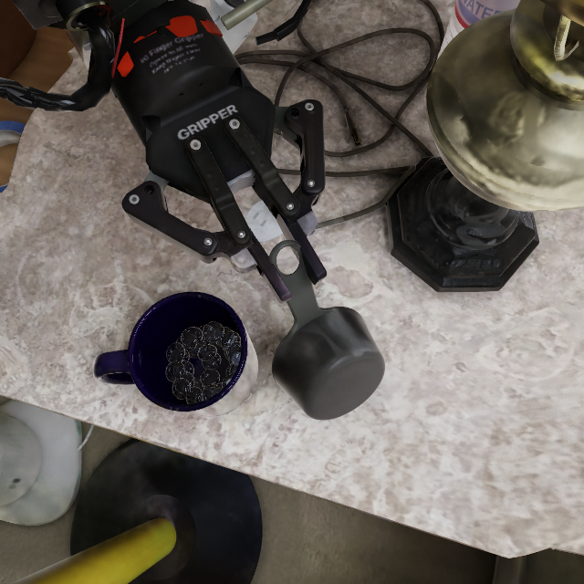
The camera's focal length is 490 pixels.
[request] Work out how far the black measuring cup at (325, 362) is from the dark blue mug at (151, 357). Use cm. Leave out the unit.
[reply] 13.8
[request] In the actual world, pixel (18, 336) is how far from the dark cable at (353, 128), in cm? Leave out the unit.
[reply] 36.9
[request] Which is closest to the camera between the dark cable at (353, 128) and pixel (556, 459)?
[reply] pixel (556, 459)
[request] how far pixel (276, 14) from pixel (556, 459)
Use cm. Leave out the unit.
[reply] 51.8
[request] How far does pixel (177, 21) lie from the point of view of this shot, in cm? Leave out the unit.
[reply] 26.8
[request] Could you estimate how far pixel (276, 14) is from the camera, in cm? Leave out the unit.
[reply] 53.7
